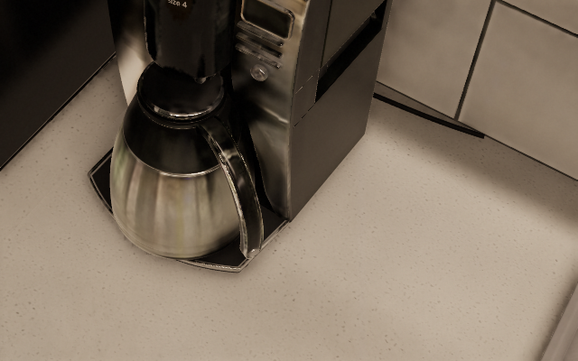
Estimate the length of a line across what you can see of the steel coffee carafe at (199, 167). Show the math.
Actual size ≈ 14.4 cm
Endpoints: (110, 169), (253, 167)
Size in the image = √((253 - 110)² + (169 - 167)²) = 143 px
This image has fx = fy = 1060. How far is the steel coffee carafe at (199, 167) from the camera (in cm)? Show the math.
Depth = focal length · actual size / size in the image = 1060 · 14.4 / 143 = 106.7 cm
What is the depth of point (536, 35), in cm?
109.6
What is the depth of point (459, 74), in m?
1.197
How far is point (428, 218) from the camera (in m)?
1.172
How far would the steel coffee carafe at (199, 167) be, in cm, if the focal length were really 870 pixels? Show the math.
Depth = focal length · actual size / size in the image = 870 · 14.4 / 143 = 87.6 cm
